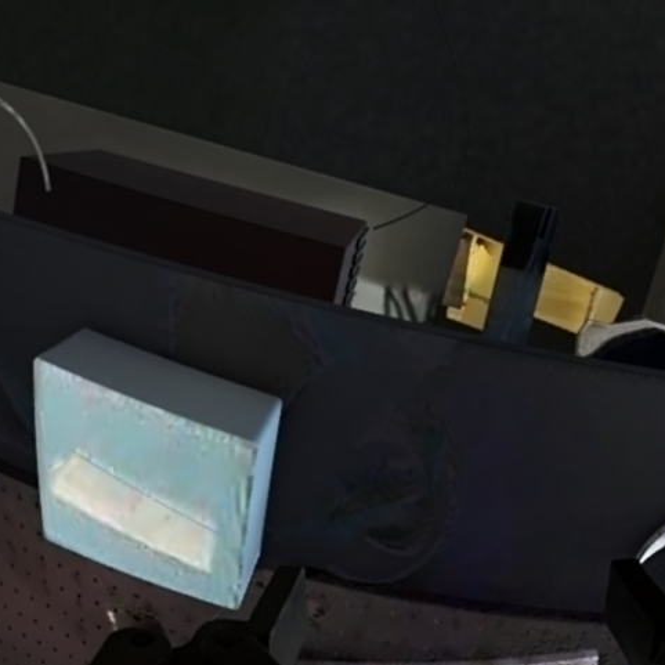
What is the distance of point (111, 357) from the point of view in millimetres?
304

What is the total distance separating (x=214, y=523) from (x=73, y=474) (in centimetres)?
7.5

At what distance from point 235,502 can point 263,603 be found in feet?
0.462

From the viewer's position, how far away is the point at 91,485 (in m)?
0.296

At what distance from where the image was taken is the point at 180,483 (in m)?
0.285

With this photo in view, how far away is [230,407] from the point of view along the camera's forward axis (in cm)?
29.4

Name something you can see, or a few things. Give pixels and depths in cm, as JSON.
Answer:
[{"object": "blue box", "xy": [195, 440], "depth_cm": 27.6}]

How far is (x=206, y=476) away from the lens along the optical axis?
0.922ft

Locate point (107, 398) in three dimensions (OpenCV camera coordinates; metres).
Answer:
(-0.103, 0.033, 0.278)

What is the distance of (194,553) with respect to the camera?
0.977 ft

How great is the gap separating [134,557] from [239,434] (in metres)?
0.103

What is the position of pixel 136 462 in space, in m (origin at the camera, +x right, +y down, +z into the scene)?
(-0.092, 0.063, 0.286)

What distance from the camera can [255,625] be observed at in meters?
0.135

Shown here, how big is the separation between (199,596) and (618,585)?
226mm

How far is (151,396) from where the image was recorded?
282 millimetres
